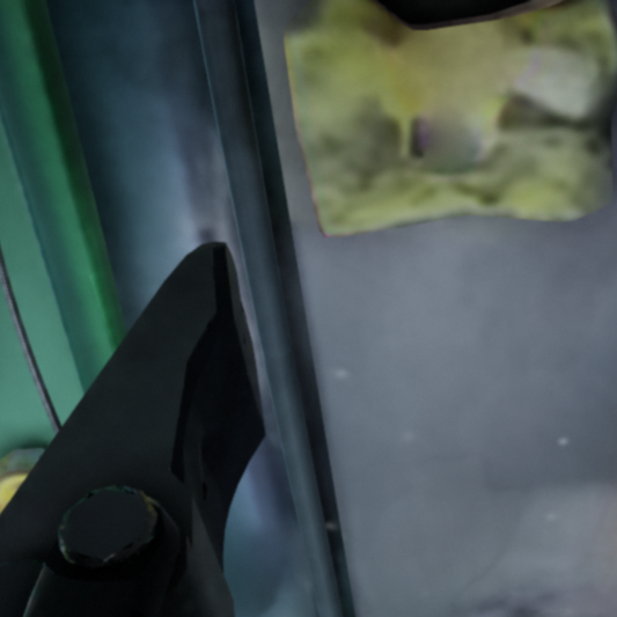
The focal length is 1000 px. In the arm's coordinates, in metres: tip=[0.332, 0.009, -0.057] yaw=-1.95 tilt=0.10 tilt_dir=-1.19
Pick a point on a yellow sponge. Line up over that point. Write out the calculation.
Yellow sponge: pixel (528, 96)
Going straight down, the gripper lands at: (445, 196)
Offset right in the picture ≈ 0.012 m
Offset up in the picture ≈ 0.017 m
Picture right, in the arm's axes = (cos(yaw), sin(yaw)) = (cos(-1.95), sin(-1.95)) = (-0.370, -0.929)
Picture up, in the arm's axes = (-sin(yaw), cos(yaw)) = (0.929, -0.370)
Move = offset right × picture right + offset up × picture up = 0.012 × (-0.370, -0.929) + 0.017 × (0.929, -0.370) = (0.011, -0.017) m
Target = tip + move = (0.332, 0.009) + (0.011, -0.017) = (0.343, -0.008) m
Length of the move = √(0.011² + (-0.017)²) = 0.02025 m
Already lined up (within 0.02 m)? 0.02025 ≥ 0.02, so no
